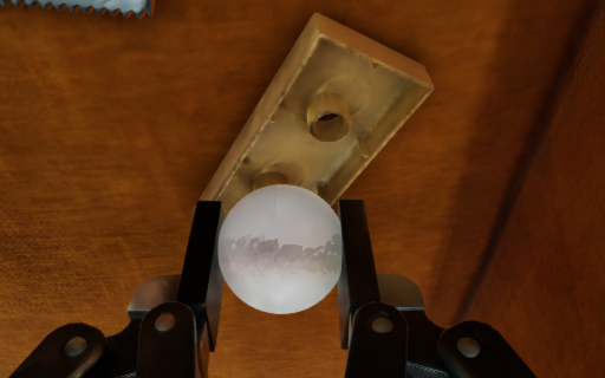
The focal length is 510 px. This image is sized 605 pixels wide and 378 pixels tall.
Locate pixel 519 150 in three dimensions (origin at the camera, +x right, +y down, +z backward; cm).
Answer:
(8.3, -1.5, -19.5)

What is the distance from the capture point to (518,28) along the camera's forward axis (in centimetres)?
15.5

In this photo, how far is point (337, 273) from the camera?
13.5 cm

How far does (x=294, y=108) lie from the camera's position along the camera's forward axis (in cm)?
15.8

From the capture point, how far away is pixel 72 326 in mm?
110

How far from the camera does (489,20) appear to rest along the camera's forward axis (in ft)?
0.495

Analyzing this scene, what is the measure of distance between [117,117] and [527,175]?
0.494ft

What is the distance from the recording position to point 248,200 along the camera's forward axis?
13.6 centimetres

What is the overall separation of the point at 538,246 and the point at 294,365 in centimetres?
16.4

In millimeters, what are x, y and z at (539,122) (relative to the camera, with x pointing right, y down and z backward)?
(87, -24, -186)

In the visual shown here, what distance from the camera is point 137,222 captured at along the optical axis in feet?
0.642

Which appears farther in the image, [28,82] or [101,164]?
[101,164]

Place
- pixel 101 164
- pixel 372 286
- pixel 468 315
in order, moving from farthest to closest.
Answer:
pixel 468 315 → pixel 101 164 → pixel 372 286

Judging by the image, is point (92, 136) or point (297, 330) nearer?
point (92, 136)

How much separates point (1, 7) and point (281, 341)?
0.206 meters

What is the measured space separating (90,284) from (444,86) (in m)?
0.169

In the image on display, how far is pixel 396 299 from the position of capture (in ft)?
0.399
